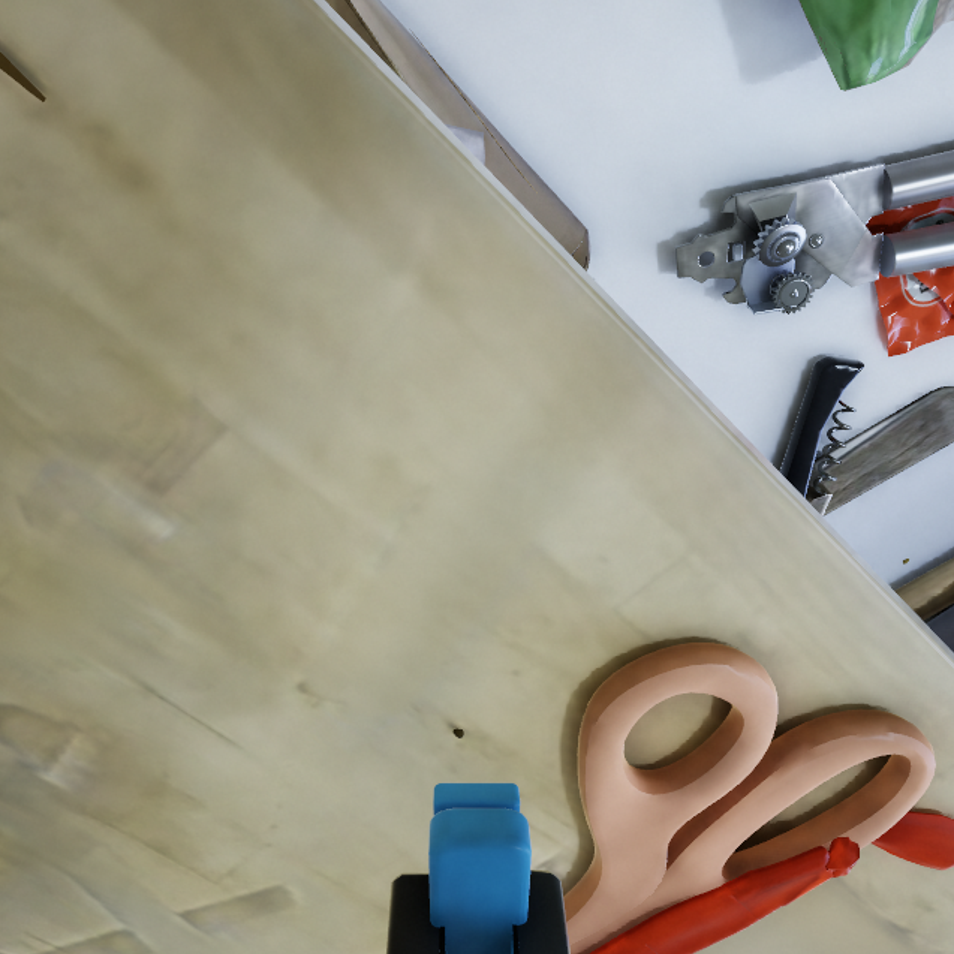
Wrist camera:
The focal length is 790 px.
<question>Compute the depth of the metal can opener at [784, 277] in camera coordinates.</question>
<answer>about 317 mm</answer>
<question>I'm trying to aim at the metal can opener at [784, 277] — tell me the sideways and up/down shift.</question>
<answer>right: 132 mm, up: 26 mm</answer>
<question>How much lateral travel brings the tool tip in line with the red packet at [924, 321]?</question>
<answer>right: 204 mm</answer>
<question>What vertical correction in the tool frame aligns the tool tip with the red packet at [924, 321]?</question>
<answer>up: 3 mm</answer>
<question>What distance along the pointing axis separates the jaws from the red packet at [924, 321]?</question>
<answer>about 262 mm</answer>
